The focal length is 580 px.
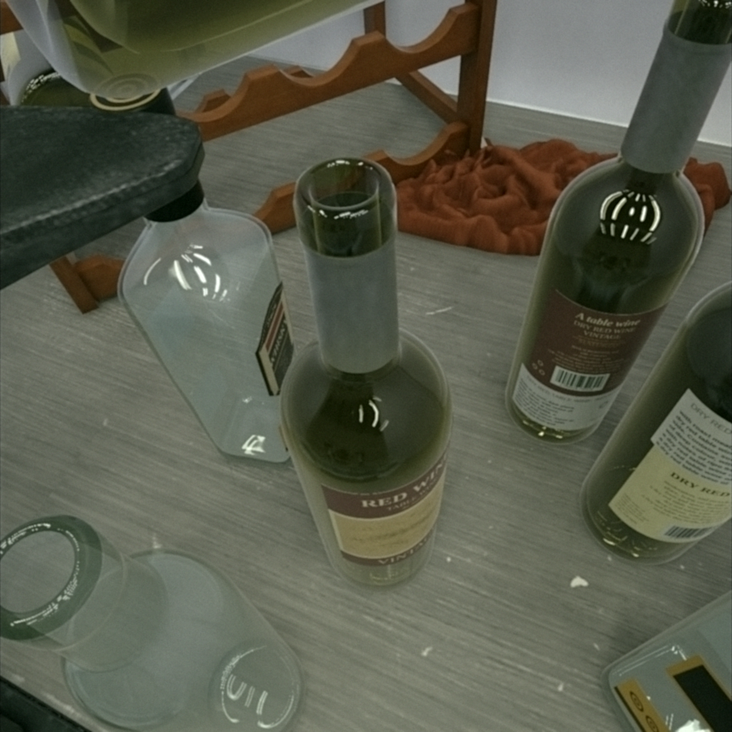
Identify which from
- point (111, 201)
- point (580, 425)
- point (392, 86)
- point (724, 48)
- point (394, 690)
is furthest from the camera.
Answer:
point (392, 86)

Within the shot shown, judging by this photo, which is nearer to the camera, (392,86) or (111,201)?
(111,201)

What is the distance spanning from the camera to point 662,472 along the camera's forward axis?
0.287 metres

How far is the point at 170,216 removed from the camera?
0.253 m

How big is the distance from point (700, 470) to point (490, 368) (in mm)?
215

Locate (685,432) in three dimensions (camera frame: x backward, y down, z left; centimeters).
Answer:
(-25.9, 3.0, -14.3)

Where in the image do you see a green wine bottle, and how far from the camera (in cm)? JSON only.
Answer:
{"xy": [394, 401], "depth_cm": 21.4}

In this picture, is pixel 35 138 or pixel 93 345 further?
pixel 93 345

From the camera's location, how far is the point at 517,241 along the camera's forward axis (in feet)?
1.740

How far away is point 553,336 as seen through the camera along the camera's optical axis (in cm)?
33.6

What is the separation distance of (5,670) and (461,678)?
282 mm

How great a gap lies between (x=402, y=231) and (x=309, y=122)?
221 millimetres

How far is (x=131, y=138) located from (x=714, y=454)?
0.262 m

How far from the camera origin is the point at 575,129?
648 millimetres

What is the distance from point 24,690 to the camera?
1.195 ft

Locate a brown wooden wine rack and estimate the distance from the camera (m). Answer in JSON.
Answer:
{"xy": [287, 96], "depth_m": 0.477}

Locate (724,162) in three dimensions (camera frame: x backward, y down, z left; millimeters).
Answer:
(-602, -212, -373)

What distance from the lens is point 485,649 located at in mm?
352

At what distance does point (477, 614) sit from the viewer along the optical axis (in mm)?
364
